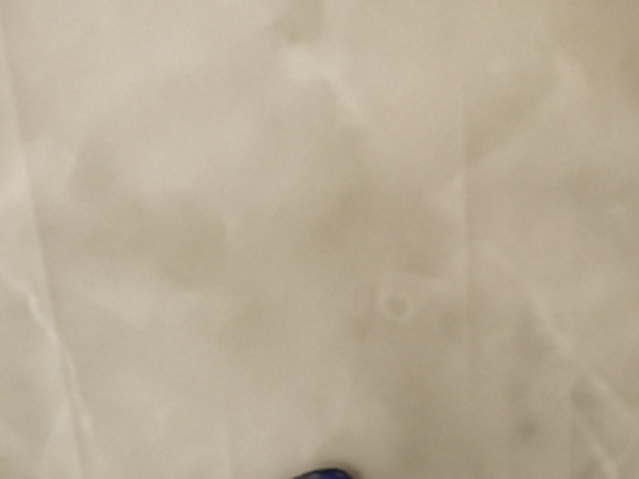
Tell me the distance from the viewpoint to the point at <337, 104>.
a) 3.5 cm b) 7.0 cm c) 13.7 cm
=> c
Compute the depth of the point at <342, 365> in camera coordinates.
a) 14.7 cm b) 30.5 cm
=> a
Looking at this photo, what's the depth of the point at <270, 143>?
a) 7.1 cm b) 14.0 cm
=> b
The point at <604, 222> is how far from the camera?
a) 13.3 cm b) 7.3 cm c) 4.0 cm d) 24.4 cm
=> a
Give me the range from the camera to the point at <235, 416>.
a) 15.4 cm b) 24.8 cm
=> a
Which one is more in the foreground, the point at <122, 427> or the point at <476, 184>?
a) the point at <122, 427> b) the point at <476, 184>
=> b
